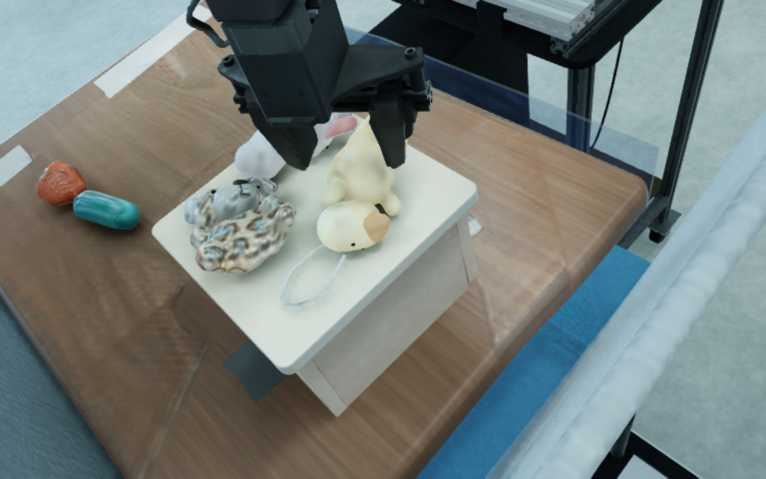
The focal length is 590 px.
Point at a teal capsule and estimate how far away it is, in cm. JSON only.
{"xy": [106, 206], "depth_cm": 51.2}
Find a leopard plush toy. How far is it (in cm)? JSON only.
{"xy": [260, 218], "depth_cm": 32.4}
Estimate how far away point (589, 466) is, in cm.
12.8
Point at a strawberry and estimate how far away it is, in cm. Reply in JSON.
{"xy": [50, 189], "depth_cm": 53.5}
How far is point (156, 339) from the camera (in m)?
0.45
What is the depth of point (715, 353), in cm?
99.9
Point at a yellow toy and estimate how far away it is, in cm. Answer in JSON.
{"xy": [354, 226], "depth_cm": 30.9}
